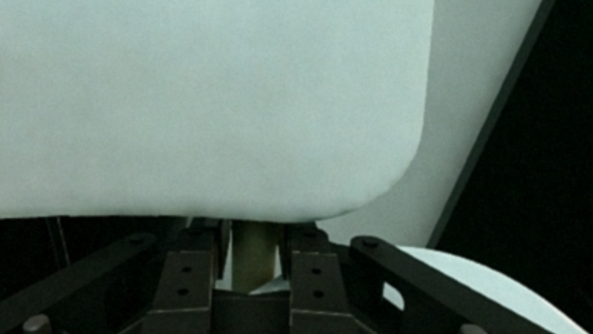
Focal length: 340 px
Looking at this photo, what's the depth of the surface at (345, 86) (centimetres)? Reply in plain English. The surface at (345, 86) is at a depth of 10.5 centimetres.
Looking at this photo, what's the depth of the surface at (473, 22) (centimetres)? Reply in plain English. The surface at (473, 22) is at a depth of 50.9 centimetres.
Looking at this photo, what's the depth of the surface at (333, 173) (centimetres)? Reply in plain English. The surface at (333, 173) is at a depth of 11.2 centimetres.
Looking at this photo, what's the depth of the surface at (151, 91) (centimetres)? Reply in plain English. The surface at (151, 91) is at a depth of 9.0 centimetres.
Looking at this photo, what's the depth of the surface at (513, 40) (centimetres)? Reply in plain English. The surface at (513, 40) is at a depth of 51.6 centimetres.
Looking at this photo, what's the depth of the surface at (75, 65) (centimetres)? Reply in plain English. The surface at (75, 65) is at a depth of 8.1 centimetres.
